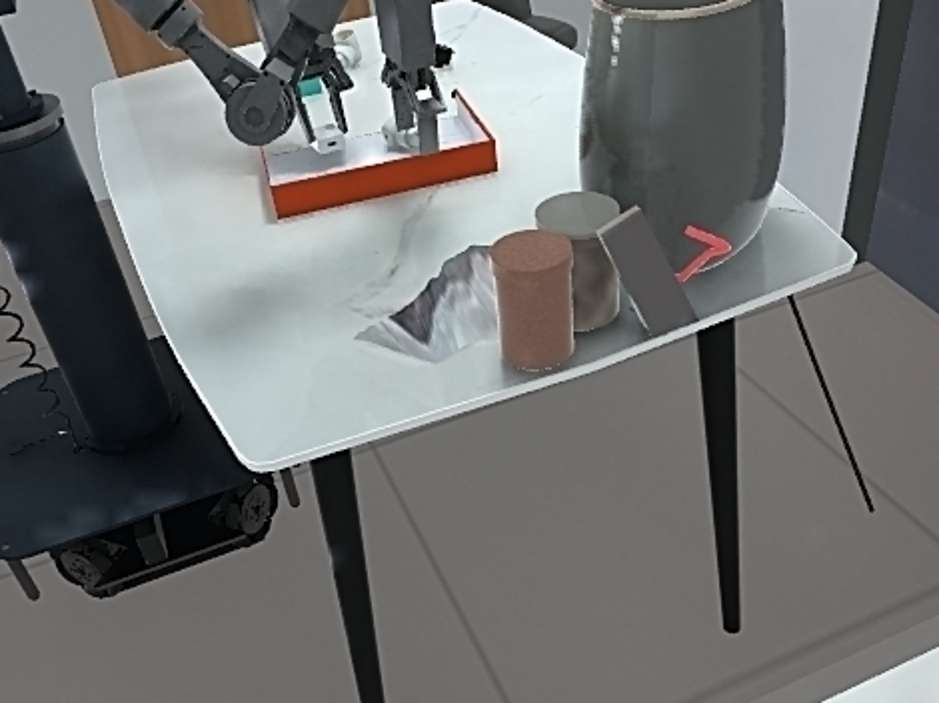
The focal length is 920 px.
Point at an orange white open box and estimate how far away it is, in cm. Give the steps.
Pixel: (464, 132)
Endpoints: (268, 181), (485, 127)
Apparent span = √((485 - 268)² + (181 - 127)²) = 224 px
Actual span ≈ 32.2 cm
Depth = focal length × actual span / apparent span = 920 × 32.2 / 224 = 132.3 cm
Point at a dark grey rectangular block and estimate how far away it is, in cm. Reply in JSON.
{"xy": [628, 228], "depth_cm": 87.0}
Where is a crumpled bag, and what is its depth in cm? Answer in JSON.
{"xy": [444, 304], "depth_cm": 97.3}
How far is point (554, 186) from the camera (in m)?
1.223
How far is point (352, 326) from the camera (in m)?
1.013
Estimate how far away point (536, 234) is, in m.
0.886
